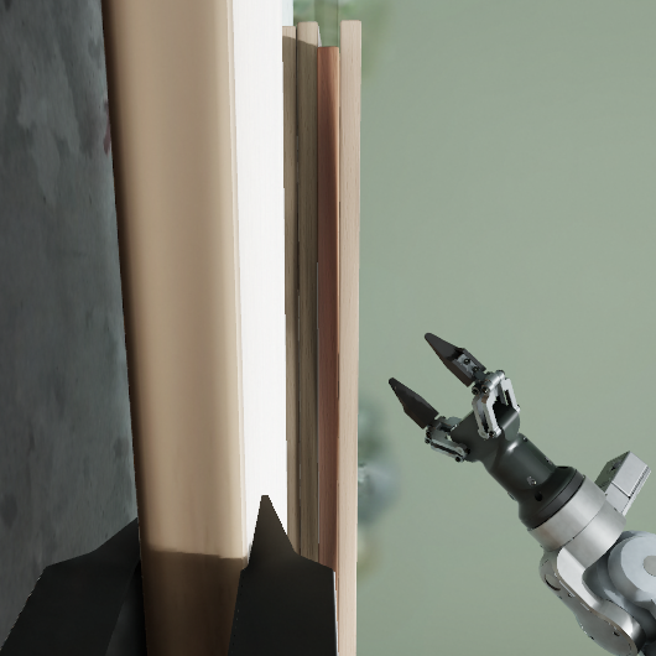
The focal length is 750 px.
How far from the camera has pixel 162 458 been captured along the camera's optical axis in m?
0.096

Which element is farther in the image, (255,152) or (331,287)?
(331,287)

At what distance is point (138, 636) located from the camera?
102 mm

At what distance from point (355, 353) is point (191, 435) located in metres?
0.468

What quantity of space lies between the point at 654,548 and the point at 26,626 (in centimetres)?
66.7

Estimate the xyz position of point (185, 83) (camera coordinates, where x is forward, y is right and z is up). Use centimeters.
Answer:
(8.4, -1.6, 2.7)

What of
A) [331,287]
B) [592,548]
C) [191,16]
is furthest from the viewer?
[592,548]

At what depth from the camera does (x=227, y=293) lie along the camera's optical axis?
0.091 meters

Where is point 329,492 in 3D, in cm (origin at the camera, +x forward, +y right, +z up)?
(55.6, 0.1, -12.1)

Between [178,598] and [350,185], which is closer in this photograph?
[178,598]

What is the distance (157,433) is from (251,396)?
1.9 cm

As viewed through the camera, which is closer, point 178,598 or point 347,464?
point 178,598

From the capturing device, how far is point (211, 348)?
0.092 meters

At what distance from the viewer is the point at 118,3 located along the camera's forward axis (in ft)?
0.268

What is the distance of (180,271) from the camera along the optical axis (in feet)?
0.294

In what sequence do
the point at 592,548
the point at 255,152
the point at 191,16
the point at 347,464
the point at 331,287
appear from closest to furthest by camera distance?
the point at 191,16 < the point at 255,152 < the point at 331,287 < the point at 347,464 < the point at 592,548

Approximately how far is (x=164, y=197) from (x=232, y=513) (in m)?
0.041

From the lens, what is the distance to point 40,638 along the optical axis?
0.088 m

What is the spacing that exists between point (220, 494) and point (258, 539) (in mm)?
18

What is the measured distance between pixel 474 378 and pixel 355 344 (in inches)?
5.86

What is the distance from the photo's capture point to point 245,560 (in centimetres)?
10.2

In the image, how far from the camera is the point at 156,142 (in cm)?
8.6

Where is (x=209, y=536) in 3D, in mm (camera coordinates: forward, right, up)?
(99, -16, -28)
